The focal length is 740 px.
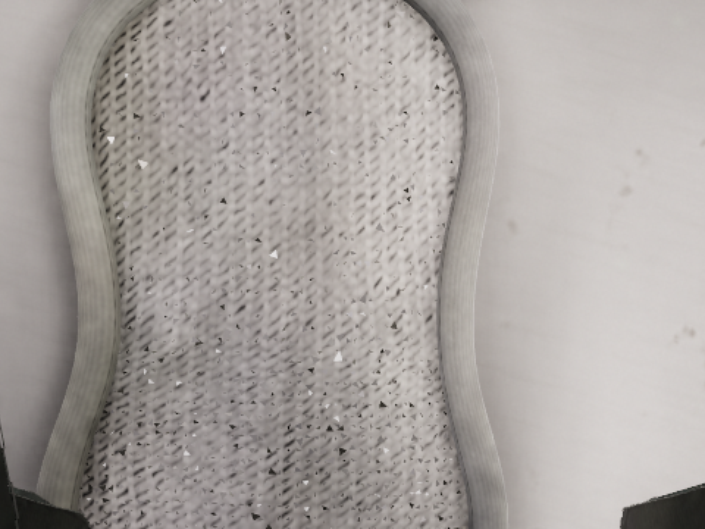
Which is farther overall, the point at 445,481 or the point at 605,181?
the point at 605,181

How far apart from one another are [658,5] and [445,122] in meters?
0.066

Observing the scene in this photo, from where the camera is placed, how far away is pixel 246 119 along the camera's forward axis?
150mm

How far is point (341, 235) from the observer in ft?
0.489

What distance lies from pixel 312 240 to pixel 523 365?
0.058 m

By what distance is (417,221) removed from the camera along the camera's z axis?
151 millimetres

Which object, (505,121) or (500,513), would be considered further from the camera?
(505,121)

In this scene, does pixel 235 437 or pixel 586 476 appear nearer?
pixel 235 437

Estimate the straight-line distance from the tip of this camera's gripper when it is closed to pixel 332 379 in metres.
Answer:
0.032

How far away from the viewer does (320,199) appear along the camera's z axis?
14.9cm

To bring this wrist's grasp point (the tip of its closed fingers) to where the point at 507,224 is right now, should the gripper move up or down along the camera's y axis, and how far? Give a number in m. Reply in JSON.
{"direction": "up", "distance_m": 0.040}

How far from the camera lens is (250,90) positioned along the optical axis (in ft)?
0.494

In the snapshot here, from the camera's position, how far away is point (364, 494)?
146 millimetres

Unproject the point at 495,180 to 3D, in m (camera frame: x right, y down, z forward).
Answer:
(0.033, -0.020, 0.170)

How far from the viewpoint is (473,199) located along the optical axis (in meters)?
0.148

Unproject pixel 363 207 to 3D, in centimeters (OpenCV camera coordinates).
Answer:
(0.2, -1.2, 15.0)

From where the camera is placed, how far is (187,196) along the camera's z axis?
0.149 metres

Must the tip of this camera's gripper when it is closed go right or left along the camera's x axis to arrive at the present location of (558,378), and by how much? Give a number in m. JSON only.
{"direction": "right", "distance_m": 0.047}

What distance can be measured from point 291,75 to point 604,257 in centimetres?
8.2

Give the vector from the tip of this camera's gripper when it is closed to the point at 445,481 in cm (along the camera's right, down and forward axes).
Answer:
(1.8, 1.3, 3.1)

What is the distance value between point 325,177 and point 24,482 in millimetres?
93

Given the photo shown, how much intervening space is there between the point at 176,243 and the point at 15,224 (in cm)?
4.3

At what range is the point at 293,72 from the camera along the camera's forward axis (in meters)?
0.151

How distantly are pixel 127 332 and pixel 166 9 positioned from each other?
67mm

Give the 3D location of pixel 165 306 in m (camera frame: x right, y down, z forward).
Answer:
(-0.037, 0.008, 0.148)
